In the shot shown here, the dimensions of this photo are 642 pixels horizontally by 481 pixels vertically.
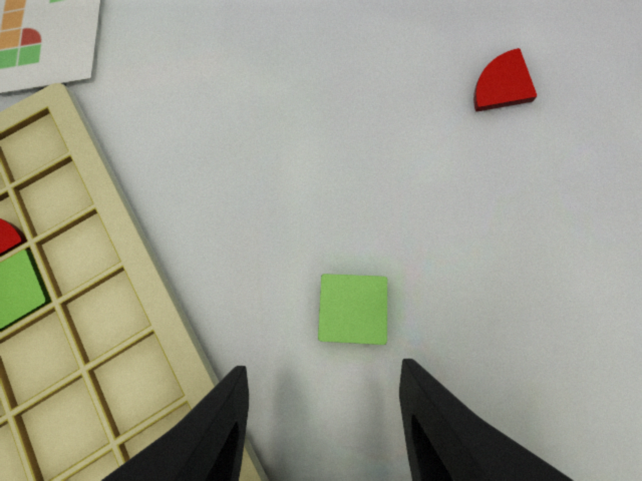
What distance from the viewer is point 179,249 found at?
0.157 meters

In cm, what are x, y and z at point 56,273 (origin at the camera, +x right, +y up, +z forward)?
(-10.5, -1.3, 15.3)

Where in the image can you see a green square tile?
[359,311]

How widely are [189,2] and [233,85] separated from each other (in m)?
0.056

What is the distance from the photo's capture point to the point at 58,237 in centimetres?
15.7

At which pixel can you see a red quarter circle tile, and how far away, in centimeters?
(499, 79), 16.2 centimeters

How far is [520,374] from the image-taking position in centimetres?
13.6

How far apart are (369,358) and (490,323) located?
46 mm

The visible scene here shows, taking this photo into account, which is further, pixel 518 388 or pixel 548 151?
pixel 548 151

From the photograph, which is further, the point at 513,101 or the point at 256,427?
the point at 513,101

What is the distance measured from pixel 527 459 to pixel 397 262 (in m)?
0.091

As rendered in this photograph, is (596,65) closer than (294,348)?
No

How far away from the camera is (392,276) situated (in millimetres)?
148

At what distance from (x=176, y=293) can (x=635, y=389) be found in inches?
6.68

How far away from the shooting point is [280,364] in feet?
0.467

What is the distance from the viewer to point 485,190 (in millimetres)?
155

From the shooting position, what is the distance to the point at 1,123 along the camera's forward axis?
17.0cm

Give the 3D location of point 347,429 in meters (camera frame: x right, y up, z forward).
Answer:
(0.009, -0.067, 0.135)

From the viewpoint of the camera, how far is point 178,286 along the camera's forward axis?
0.153 m
